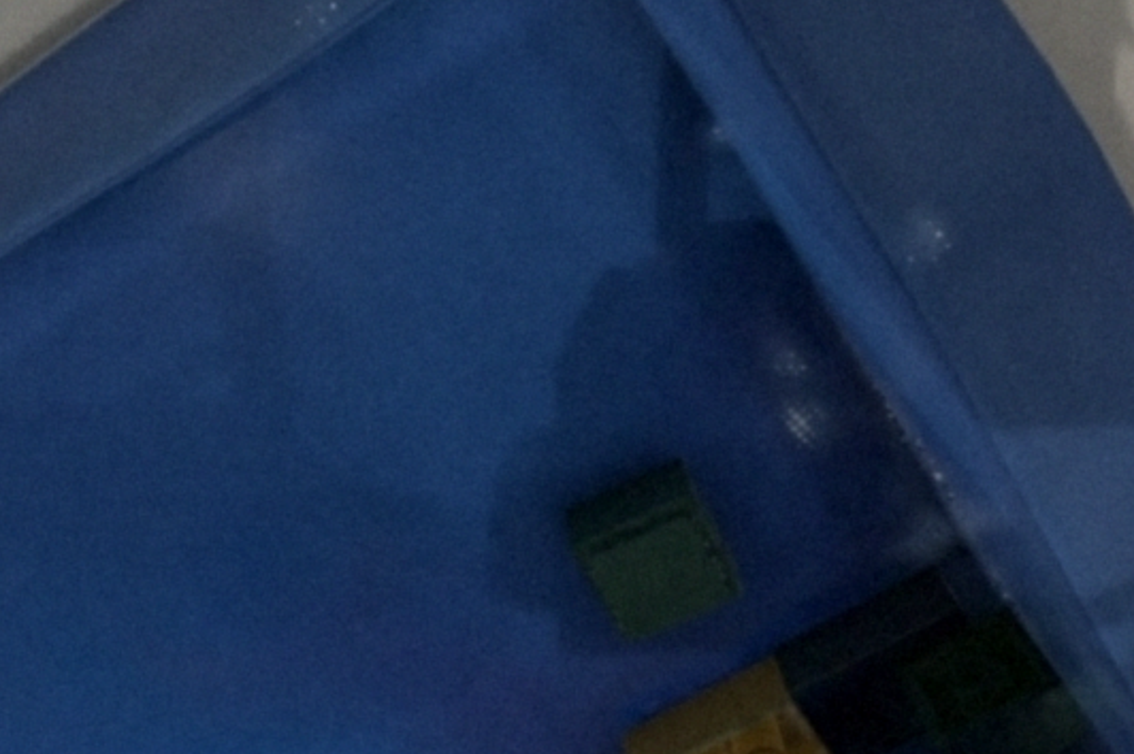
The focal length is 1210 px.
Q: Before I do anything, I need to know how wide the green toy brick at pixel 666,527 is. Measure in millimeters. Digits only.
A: 17
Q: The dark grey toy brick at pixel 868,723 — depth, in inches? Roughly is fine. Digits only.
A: 6
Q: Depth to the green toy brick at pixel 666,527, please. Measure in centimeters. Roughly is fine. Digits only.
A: 14
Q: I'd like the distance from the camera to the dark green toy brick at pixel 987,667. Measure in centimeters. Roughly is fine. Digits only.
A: 14
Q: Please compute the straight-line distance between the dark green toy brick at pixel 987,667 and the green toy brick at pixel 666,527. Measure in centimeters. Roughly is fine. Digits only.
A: 4
